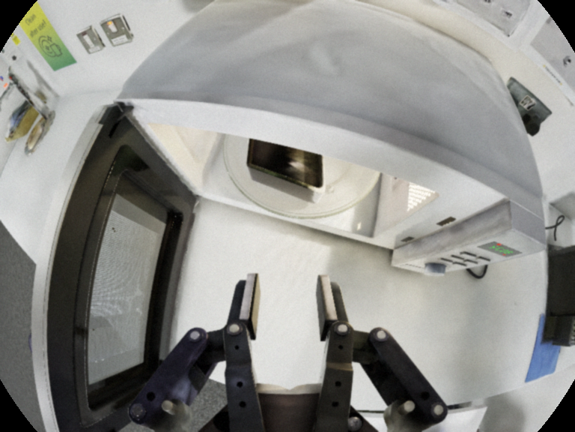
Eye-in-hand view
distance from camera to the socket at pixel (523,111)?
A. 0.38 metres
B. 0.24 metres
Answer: B. 0.24 metres
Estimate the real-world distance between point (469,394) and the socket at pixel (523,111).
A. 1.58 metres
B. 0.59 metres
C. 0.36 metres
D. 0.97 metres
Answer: B. 0.59 metres
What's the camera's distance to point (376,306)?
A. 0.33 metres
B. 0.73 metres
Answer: A. 0.33 metres
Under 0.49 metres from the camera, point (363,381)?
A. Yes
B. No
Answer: A. Yes
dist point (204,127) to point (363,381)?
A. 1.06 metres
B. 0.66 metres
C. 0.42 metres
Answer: C. 0.42 metres
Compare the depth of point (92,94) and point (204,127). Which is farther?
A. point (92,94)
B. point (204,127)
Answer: A. point (92,94)
